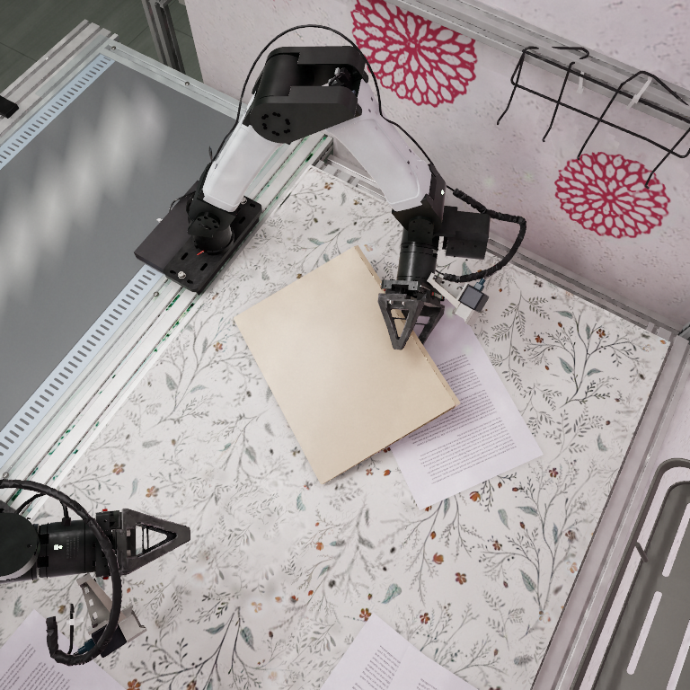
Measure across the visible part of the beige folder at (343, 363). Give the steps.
Real size ≈ 31.1 cm
Opposite edges: (295, 280), (391, 444)
Size in pixels = √((391 - 295)² + (444 - 280)²) = 190 px
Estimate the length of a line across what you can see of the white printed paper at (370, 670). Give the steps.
Real size ≈ 6.8 cm
Opposite edges: (346, 651), (388, 685)
Size in pixels = √((388 - 346)² + (685 - 651)²) = 54 px
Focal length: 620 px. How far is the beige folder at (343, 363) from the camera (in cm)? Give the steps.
Depth = focal length · real size / size in pixels = 620 · 31.1 / 190 = 101.5 cm
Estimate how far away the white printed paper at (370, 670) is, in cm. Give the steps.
Depth = focal length · real size / size in pixels = 620 · 6.8 / 54 = 78.1 cm
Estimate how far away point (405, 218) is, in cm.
86.9
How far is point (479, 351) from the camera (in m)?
1.01
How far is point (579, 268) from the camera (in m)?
1.11
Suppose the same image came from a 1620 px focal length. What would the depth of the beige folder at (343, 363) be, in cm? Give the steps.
Depth = focal length · real size / size in pixels = 1620 · 31.1 / 190 = 265.2 cm
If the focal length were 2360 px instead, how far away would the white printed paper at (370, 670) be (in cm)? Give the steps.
Depth = focal length · real size / size in pixels = 2360 · 6.8 / 54 = 297.2 cm
